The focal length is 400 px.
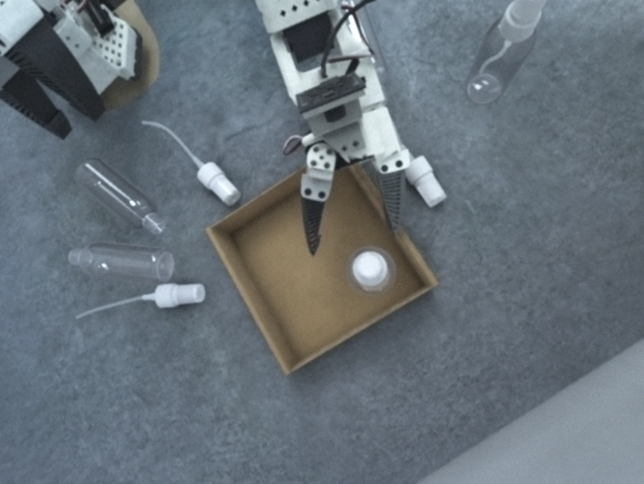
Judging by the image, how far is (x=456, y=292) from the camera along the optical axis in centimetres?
37.2

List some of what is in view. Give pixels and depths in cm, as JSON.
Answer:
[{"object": "clear bottle", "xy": [106, 180], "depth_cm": 39.6}]

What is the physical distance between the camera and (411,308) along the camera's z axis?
37.5cm

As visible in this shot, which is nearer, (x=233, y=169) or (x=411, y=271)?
(x=411, y=271)

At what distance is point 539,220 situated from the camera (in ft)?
1.211

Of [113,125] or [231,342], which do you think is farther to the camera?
[113,125]

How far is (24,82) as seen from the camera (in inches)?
9.41

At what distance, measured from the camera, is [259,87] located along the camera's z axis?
1.390 ft

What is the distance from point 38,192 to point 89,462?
303mm

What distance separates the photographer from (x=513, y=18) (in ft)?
0.919

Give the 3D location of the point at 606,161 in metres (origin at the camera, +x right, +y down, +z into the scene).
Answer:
(0.257, -0.073, 0.367)

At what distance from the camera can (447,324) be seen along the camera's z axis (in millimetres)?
369

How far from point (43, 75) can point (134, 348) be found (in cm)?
29.2

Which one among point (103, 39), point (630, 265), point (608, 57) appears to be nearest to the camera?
point (630, 265)

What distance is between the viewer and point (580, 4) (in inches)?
15.22

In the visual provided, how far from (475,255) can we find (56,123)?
1.160 feet

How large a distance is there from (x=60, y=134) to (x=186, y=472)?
32.8cm

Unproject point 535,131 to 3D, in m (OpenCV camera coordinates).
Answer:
(0.200, -0.103, 0.379)
